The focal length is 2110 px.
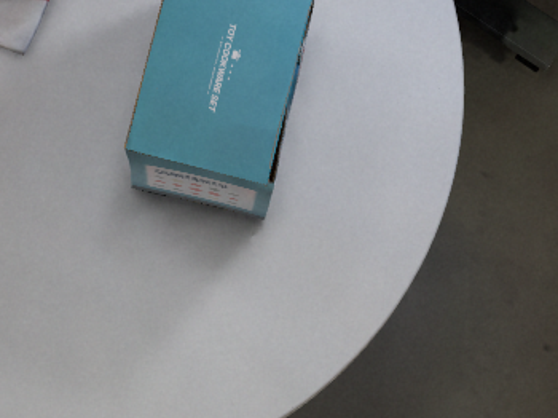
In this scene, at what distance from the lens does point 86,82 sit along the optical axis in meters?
2.315

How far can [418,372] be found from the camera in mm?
3003

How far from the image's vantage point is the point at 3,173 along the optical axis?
7.490 ft

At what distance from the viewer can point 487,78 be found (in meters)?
3.123

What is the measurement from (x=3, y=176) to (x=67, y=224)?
87 millimetres

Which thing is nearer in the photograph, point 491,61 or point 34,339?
point 34,339

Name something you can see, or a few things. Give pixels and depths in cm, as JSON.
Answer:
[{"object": "teal box", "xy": [200, 45], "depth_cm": 216.1}]

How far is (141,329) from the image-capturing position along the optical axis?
7.382 ft

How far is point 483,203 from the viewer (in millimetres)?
3073

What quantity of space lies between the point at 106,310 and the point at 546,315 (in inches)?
38.20

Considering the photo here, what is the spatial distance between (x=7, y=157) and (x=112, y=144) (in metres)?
0.115

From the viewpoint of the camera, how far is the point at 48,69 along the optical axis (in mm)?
2316

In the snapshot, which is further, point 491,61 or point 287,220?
point 491,61

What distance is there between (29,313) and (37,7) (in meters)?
0.342

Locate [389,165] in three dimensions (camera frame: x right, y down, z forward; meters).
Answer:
(0.122, -0.048, 2.316)

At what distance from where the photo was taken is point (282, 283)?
2.274 m

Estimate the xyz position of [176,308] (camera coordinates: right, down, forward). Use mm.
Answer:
(-110, 107, 2258)

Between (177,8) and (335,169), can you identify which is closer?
(177,8)
